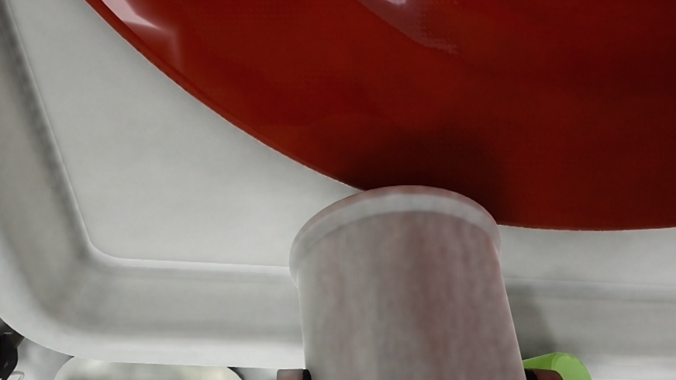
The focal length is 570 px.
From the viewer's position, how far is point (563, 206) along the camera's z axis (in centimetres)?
14.0

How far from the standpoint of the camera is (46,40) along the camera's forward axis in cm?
12.8

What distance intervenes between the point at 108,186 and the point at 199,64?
74mm

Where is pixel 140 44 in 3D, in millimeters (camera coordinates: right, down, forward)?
(-36, -26, 101)

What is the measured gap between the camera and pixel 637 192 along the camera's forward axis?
0.455 feet

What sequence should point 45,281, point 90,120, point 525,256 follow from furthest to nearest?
1. point 525,256
2. point 45,281
3. point 90,120

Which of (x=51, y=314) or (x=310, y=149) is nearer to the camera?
(x=310, y=149)

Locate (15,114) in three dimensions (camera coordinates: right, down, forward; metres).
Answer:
(-0.080, -0.019, 0.136)

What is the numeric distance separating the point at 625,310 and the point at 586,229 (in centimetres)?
8.0

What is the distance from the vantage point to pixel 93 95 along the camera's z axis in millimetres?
139

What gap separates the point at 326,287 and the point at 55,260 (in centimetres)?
10.7

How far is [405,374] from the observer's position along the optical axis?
0.286ft

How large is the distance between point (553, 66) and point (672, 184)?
0.04 meters

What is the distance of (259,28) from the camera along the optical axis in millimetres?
107

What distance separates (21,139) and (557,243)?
16.2 centimetres

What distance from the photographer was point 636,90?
0.424 ft

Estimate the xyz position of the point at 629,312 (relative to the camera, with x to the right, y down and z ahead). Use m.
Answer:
(0.102, 0.043, 0.204)

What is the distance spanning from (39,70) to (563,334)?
180 mm

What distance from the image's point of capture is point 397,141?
127mm

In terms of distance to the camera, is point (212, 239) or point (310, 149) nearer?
point (310, 149)

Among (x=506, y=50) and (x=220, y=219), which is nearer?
(x=506, y=50)

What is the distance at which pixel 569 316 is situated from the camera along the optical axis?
20.1 centimetres

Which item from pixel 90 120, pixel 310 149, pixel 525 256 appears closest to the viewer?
pixel 310 149
